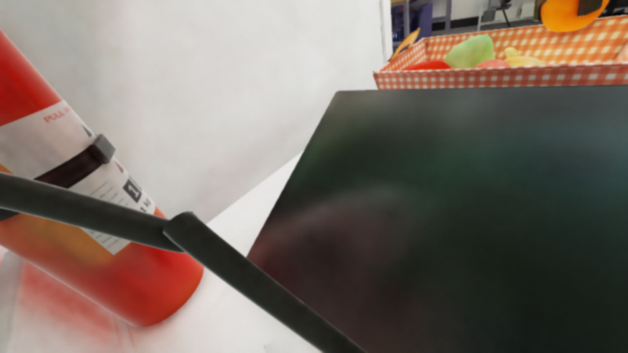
depth to point (247, 234) (cm): 29.4
the plush orange at (553, 10) depth value (cm): 27.7
estimated depth of point (370, 345) (cm): 15.4
